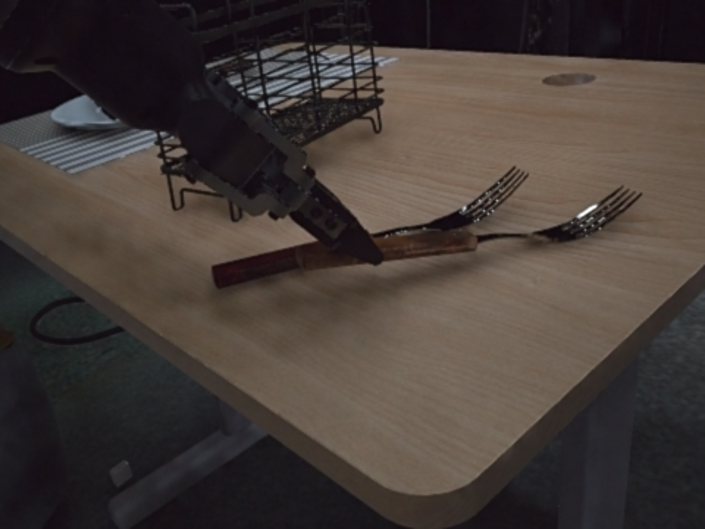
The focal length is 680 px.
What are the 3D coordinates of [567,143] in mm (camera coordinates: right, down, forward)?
(166, -94, 535)

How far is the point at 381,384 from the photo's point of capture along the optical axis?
0.976ft

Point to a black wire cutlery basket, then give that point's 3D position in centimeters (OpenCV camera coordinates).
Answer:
(315, 110), at (-2.9, -11.7, 51.4)

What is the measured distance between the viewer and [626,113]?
57.9 cm

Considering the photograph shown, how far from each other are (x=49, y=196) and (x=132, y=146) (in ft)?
0.40

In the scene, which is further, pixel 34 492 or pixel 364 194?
pixel 34 492

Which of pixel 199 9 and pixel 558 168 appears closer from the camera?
pixel 558 168

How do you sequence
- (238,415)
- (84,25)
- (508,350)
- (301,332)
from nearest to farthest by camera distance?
(84,25), (508,350), (301,332), (238,415)

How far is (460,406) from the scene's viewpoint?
280 millimetres

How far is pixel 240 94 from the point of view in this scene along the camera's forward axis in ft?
1.07

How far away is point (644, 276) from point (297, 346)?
0.18m

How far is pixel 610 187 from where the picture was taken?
1.486ft

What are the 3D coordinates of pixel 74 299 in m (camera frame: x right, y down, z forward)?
(-0.700, 0.087, 1.663)

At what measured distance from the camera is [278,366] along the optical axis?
12.48 inches

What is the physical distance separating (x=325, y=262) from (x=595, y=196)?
0.658 ft

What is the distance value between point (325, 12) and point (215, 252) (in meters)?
1.64

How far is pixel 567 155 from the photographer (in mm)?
513

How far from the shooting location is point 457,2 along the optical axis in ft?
6.46
